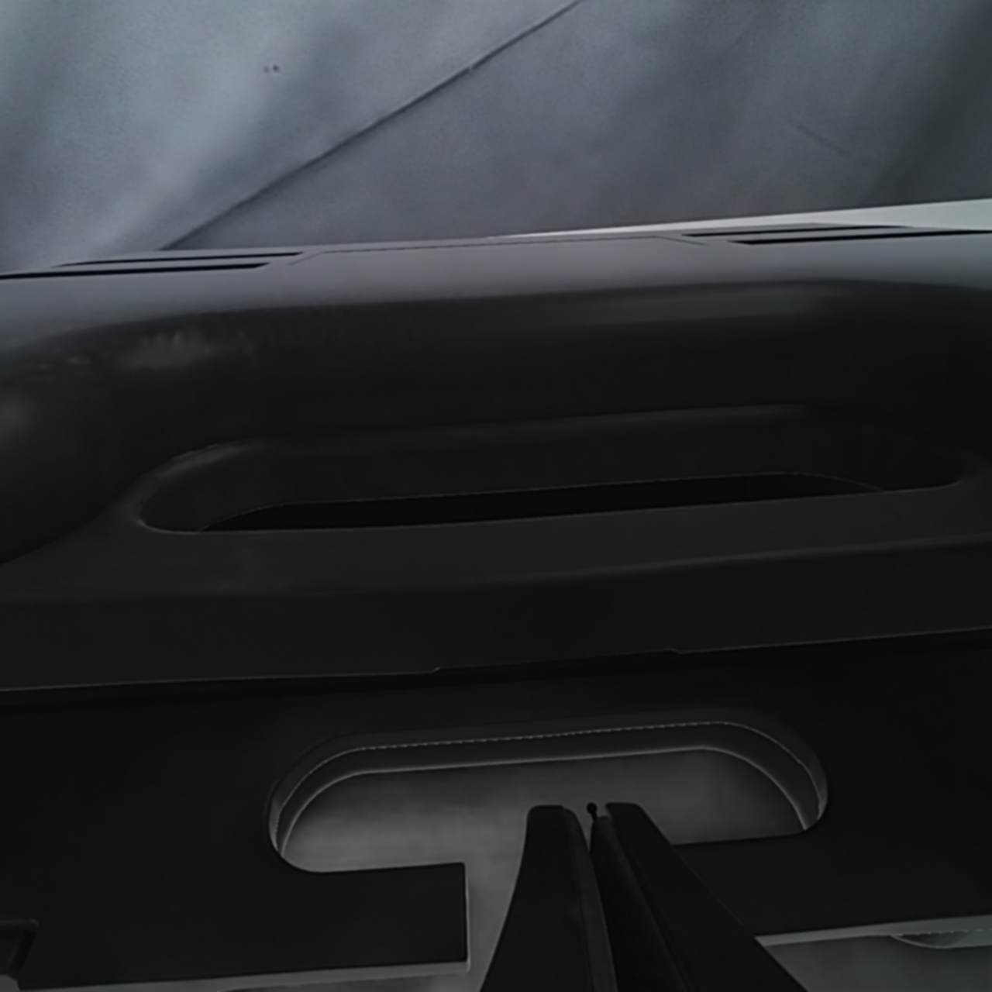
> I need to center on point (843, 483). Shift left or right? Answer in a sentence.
With respect to the fingers, point (843, 483) is located on the right.
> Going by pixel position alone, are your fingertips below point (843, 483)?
Yes.
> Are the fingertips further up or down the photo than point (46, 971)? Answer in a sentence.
The fingertips are further up in the photo.
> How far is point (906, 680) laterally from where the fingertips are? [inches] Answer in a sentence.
Centering the tool tip on point (906, 680) calls for a sideways translation of 2.6 inches to the right.
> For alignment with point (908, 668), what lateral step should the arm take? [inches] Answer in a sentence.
The lateral move that lines the hand up with point (908, 668) is 2.7 inches to the right.
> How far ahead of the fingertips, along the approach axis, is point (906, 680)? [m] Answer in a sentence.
Moving straight along its axis, the tool tip reaches the level of point (906, 680) after 0.038 meters.
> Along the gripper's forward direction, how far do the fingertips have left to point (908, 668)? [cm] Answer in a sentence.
The approach-axis offset between the TCP and point (908, 668) is 4.1 centimeters.
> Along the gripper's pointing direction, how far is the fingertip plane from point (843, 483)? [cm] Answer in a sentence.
In the gripper's forward direction, the gap from the tips to point (843, 483) measures 12.3 centimeters.
